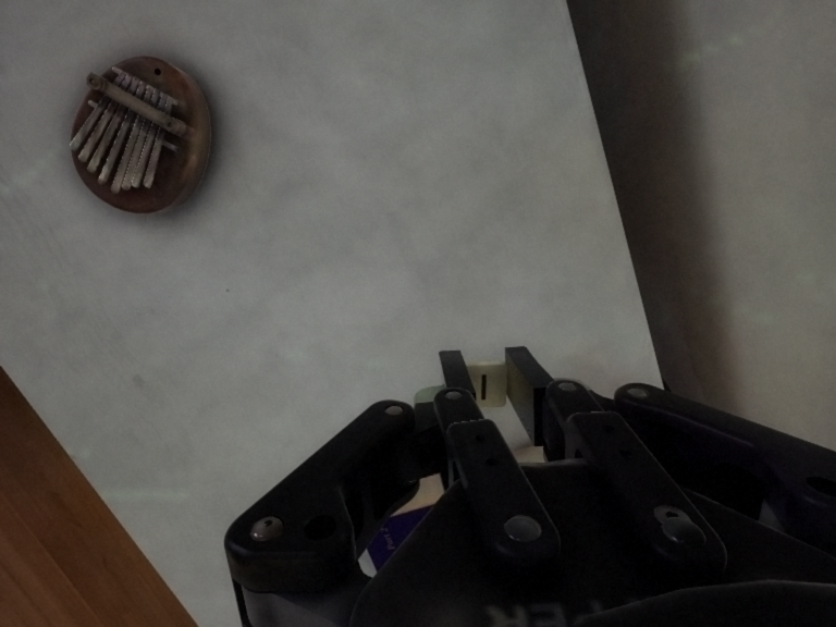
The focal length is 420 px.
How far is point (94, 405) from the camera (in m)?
0.247
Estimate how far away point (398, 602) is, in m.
0.064
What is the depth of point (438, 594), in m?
0.065
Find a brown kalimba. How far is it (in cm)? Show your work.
Location: (137, 151)
Edge pixels: (120, 209), (164, 61)
Size in pixels = sqrt((164 - 120)**2 + (209 - 61)**2) = 154 px
Physical size ~ 7.0 cm
Depth = focal length * physical size / size in pixels = 420 * 7.0 / 154 = 19.1 cm
